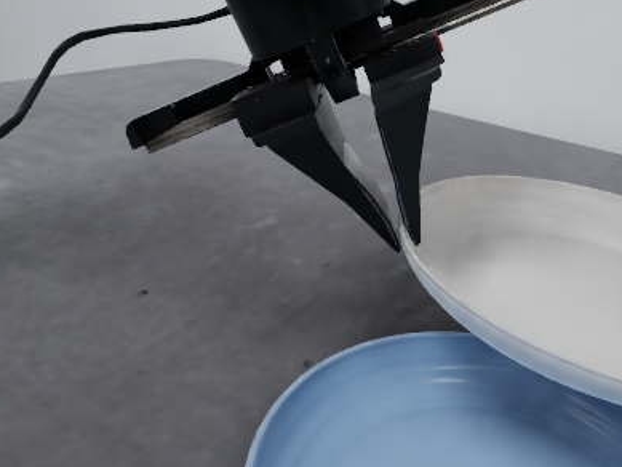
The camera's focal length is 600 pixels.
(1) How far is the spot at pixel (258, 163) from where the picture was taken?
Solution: 58.9 cm
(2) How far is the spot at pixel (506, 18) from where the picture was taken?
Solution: 78.0 cm
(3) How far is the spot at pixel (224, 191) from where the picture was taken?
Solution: 52.0 cm
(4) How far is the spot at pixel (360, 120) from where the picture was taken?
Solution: 77.2 cm
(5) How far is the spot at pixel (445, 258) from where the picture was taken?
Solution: 29.2 cm
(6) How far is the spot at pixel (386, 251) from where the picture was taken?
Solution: 44.2 cm
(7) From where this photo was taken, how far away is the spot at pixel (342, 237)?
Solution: 45.8 cm
